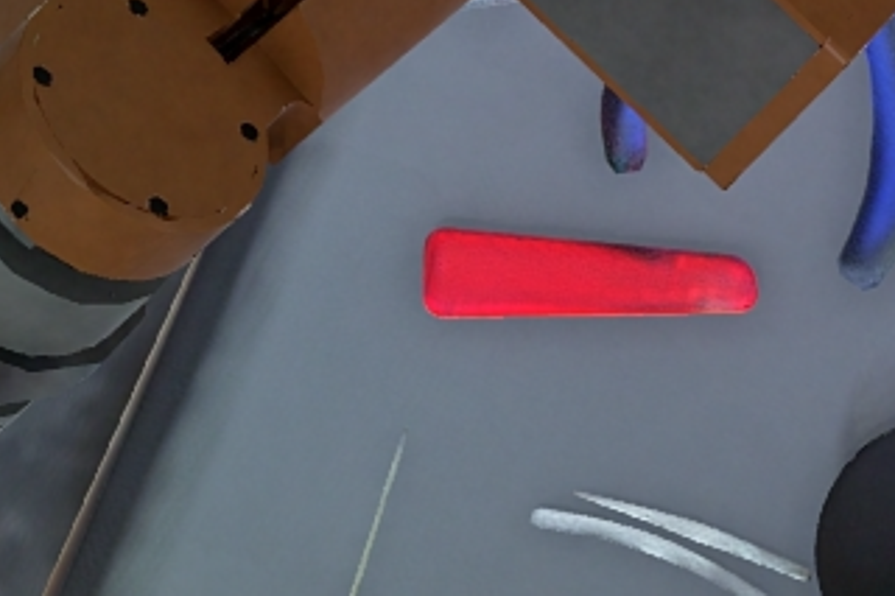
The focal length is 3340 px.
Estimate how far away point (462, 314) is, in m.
0.828
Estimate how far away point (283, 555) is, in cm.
83.7
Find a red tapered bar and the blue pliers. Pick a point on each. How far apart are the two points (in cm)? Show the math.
Red tapered bar: at (527, 281), depth: about 82.8 cm
Blue pliers: at (893, 202), depth: about 82.3 cm
Gap across the image: about 9.3 cm
Depth gap = 82.8 - 82.3 = 0.5 cm
Total distance = sqrt(gap across the image^2 + depth gap^2) = sqrt(9.3^2 + 0.5^2) = 9.3 cm
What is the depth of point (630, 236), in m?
0.840
